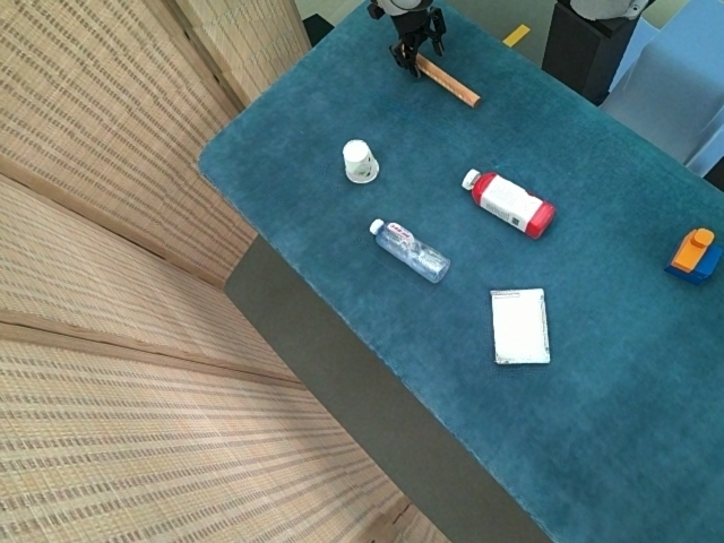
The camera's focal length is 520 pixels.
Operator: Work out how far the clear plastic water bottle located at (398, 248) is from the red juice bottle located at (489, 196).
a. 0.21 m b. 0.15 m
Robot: a
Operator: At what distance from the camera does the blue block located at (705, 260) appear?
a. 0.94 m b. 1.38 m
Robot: a
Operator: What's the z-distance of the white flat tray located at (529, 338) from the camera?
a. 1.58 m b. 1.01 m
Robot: b
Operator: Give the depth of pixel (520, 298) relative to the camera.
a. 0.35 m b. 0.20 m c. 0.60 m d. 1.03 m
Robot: d
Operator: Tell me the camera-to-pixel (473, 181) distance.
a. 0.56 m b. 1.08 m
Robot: b
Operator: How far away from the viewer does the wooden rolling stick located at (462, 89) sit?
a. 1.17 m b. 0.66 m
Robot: a
